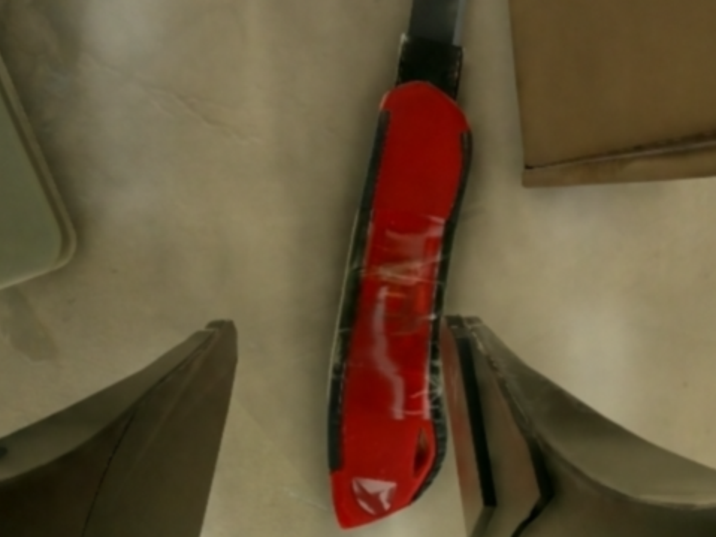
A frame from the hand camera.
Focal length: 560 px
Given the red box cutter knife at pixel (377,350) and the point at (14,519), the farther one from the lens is the red box cutter knife at pixel (377,350).
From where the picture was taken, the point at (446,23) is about 17.7 cm away.
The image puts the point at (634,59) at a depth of 10.7 cm.
